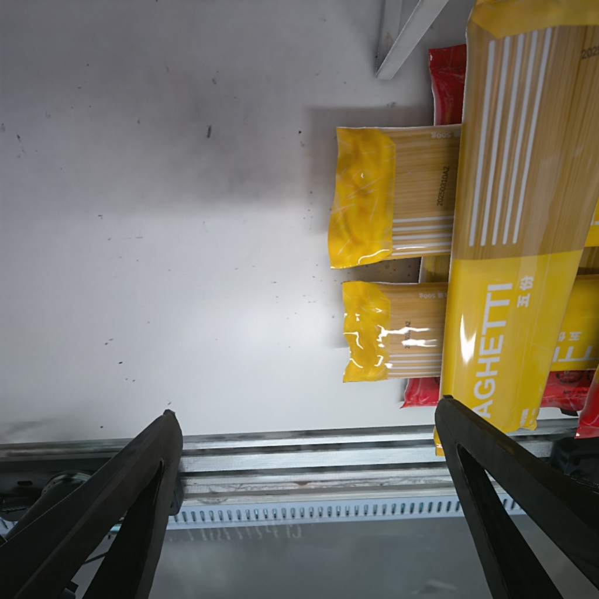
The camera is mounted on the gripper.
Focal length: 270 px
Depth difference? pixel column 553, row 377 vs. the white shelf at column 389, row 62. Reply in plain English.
The additional distance from the camera to pixel column 553, row 377, beyond the white shelf at column 389, row 62, is 73 millimeters.
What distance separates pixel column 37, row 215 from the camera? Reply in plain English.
In this image, the depth of pixel column 37, row 215 is roughly 220 millimeters.
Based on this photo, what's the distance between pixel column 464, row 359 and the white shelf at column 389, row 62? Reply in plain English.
The white shelf at column 389, row 62 lies at a distance from pixel column 464, row 359 of about 196 millimeters.
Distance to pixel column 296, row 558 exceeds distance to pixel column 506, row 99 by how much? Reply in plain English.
The range offset of pixel column 296, row 558 beyond pixel column 506, row 99 is 232 millimeters.
